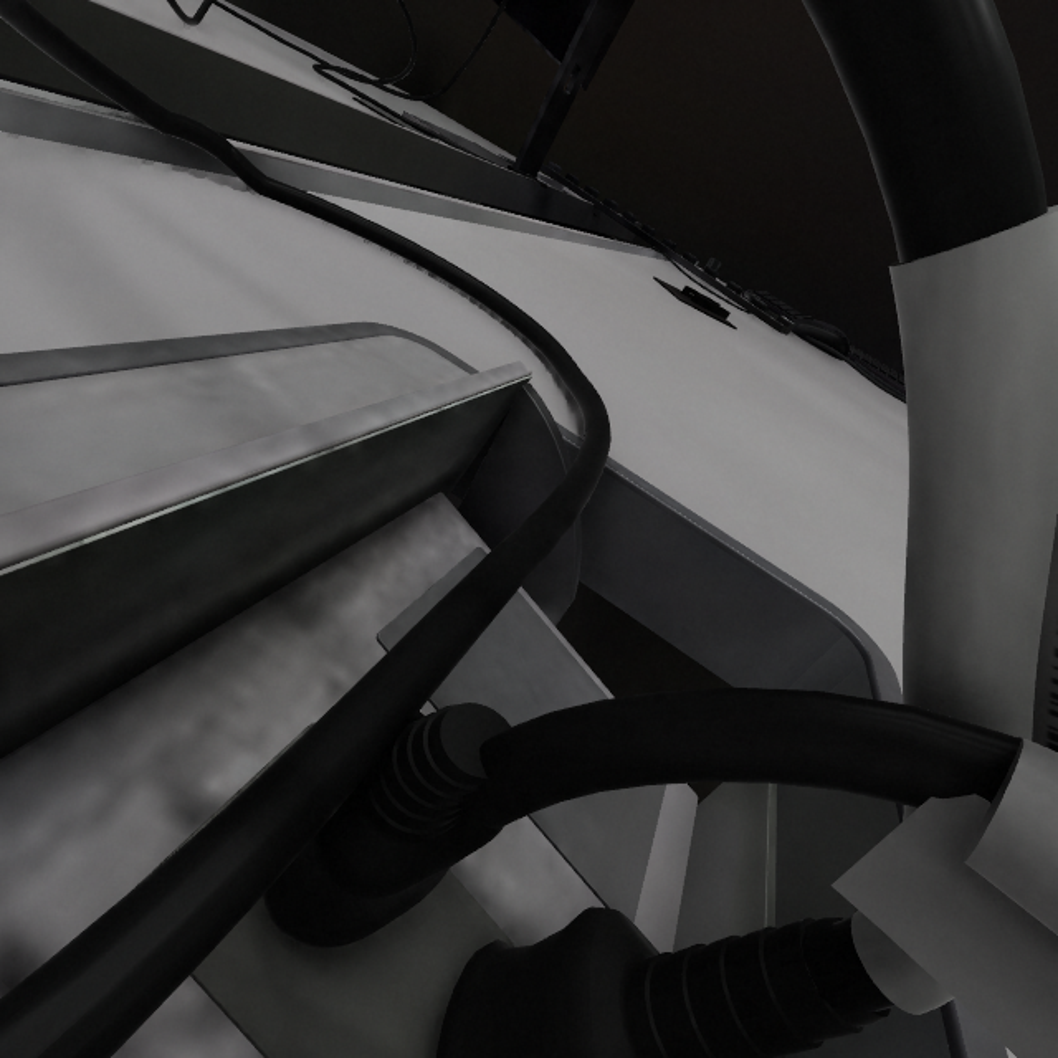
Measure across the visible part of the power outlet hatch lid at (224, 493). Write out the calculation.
Real size ≈ 4.2 cm
Endpoints: (150, 367), (280, 588)
Size in pixels = √((280 - 150)² + (588 - 367)²) = 256 px
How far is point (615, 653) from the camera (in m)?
1.368
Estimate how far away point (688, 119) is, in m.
1.655
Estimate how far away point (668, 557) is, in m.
0.162
